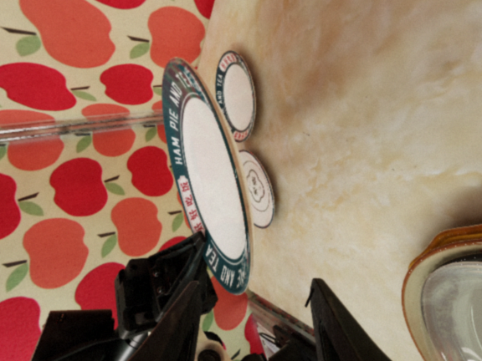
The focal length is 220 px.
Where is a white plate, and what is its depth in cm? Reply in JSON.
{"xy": [188, 116], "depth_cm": 18.8}
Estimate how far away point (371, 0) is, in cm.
20.0
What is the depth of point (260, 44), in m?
0.356
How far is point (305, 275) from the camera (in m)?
0.409
